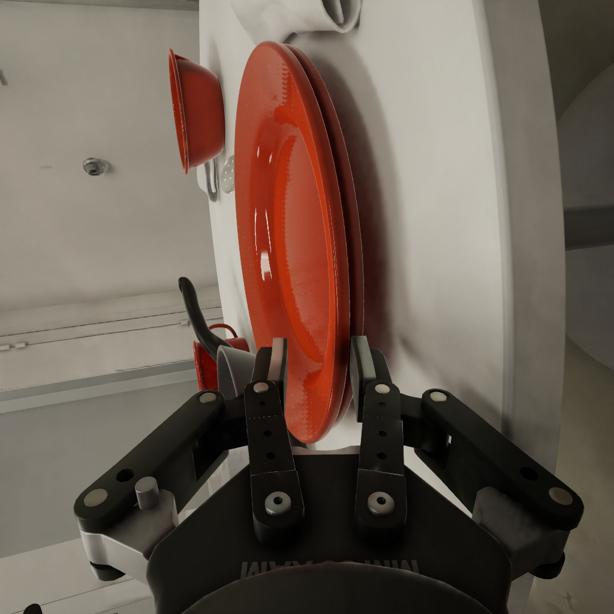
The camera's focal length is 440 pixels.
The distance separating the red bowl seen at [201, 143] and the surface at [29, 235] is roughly 43.3 inches.
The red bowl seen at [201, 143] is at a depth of 24.1 inches.
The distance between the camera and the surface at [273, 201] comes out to 14.8 inches.
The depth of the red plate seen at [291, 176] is 12.1 inches.
